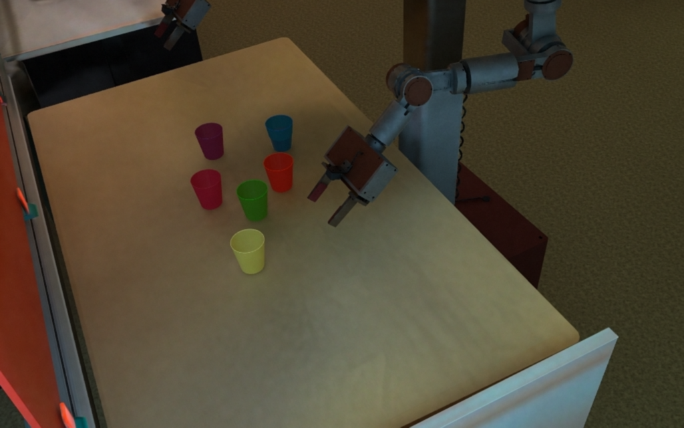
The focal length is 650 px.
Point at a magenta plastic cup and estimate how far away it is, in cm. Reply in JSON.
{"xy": [211, 144], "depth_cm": 177.4}
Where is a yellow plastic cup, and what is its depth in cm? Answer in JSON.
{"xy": [248, 259], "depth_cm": 144.6}
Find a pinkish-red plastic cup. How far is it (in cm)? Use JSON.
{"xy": [206, 185], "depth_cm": 168.3}
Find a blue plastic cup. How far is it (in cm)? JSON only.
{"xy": [279, 137], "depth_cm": 178.7}
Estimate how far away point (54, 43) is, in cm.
232.4
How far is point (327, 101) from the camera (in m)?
2.010
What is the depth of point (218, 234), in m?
1.596
